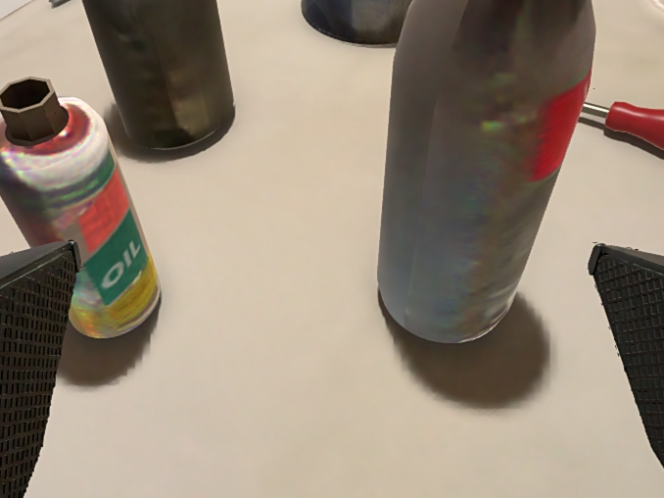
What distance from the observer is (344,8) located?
1.412 feet

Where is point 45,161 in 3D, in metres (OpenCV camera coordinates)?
(-0.097, -0.030, 0.210)

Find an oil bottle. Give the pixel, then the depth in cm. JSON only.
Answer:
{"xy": [62, 157], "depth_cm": 21.2}

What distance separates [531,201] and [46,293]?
0.574 feet

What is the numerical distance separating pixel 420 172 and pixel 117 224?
0.12m

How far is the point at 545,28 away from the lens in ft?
0.58

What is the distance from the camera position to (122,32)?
1.032 ft

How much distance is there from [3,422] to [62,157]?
15.7cm

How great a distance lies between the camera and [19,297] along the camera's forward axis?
78 mm

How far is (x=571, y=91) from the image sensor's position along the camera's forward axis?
0.19 m

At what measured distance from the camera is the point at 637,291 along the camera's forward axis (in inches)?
3.80

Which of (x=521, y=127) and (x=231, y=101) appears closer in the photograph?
(x=521, y=127)

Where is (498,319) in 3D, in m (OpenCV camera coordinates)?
(0.072, 0.030, 0.284)

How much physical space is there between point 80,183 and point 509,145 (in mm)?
145

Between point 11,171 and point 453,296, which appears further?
point 453,296

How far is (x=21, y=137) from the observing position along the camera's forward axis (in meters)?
0.21

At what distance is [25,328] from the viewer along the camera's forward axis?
0.08 metres

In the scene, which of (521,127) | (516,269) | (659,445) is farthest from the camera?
(516,269)
